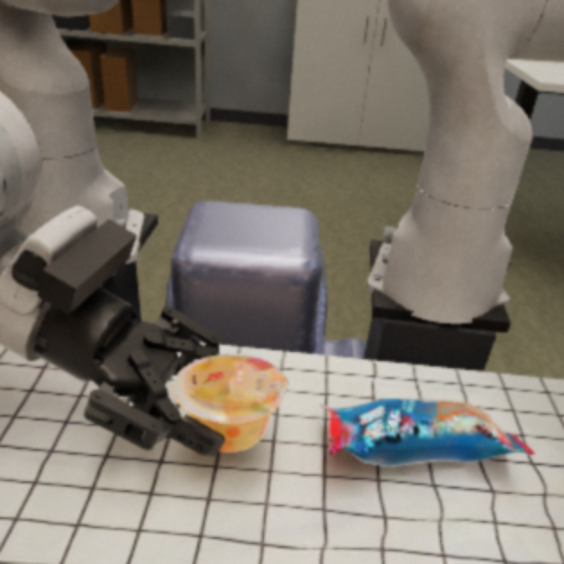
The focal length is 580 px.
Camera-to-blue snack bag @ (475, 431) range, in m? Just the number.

0.485

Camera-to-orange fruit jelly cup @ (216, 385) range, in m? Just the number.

0.460

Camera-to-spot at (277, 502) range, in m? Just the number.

0.454

